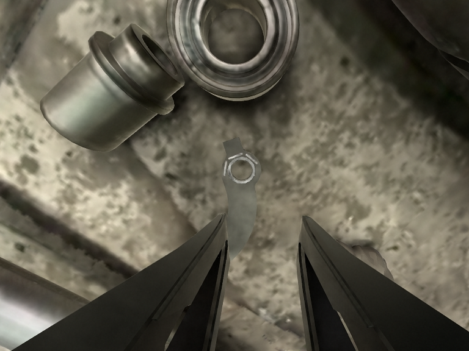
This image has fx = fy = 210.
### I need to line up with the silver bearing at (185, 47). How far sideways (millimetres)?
31 millimetres to the left, roughly.

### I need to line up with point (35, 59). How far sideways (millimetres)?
103 millimetres to the left, roughly.

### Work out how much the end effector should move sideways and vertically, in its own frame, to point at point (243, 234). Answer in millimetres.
Move 11 millimetres to the left and 19 millimetres down.

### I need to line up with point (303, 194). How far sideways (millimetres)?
23 millimetres to the right, roughly.

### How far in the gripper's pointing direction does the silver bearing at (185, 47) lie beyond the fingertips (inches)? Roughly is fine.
The silver bearing at (185, 47) is 1 inch ahead.

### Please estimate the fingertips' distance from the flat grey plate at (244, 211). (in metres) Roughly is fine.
Looks like 0.02 metres.

